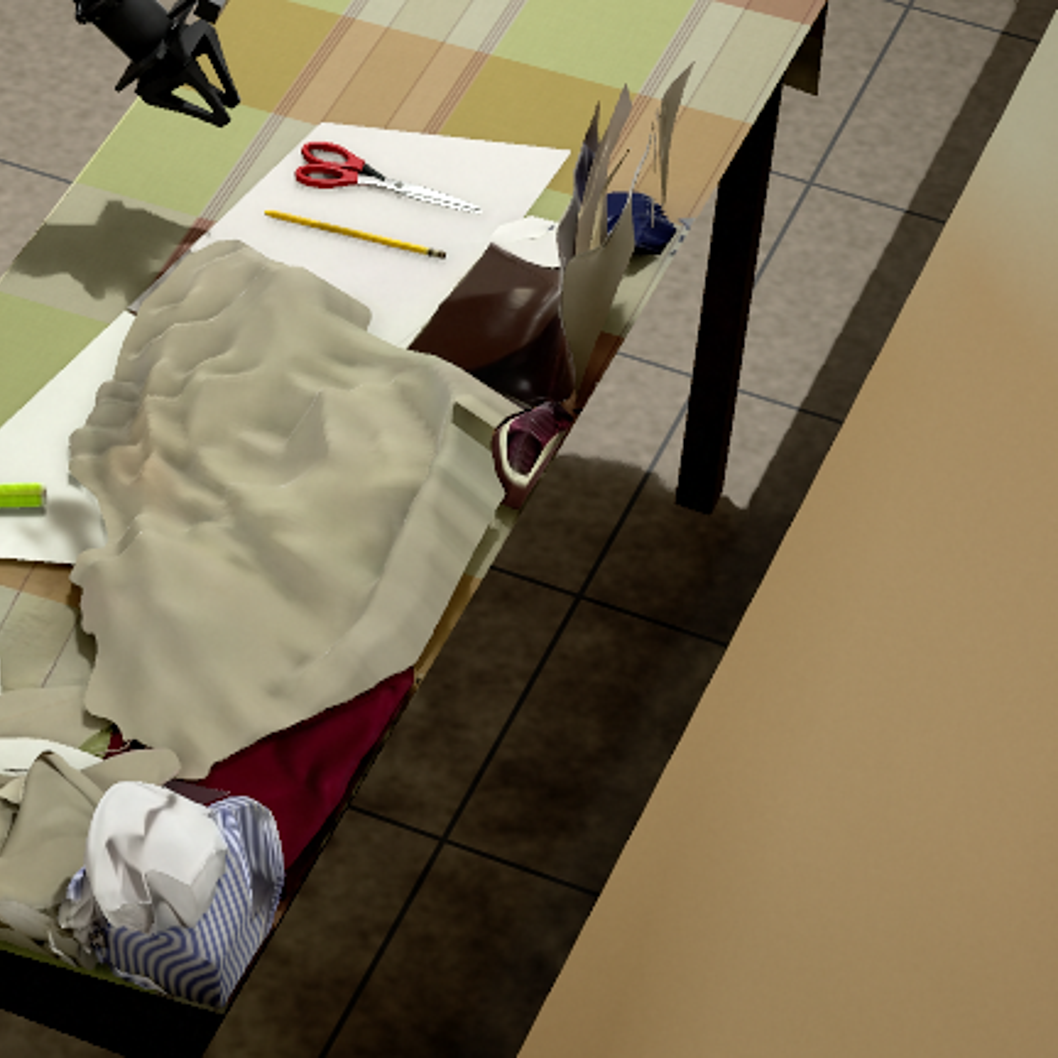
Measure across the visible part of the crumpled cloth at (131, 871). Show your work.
Physical size ≈ 11.3 cm
Opposite edges: (83, 854), (212, 902)
Size in the image = sqrt((212 - 83)^2 + (902 - 854)^2) = 138 px
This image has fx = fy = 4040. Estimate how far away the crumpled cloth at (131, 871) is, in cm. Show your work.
Depth = focal length * physical size / size in the image = 4040 * 11.3 / 138 = 330.8 cm
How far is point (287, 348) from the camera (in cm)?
365.4
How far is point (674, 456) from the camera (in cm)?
469.3
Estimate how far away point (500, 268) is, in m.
3.79
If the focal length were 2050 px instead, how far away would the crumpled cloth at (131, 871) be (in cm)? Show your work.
Depth = focal length * physical size / size in the image = 2050 * 11.3 / 138 = 167.9 cm
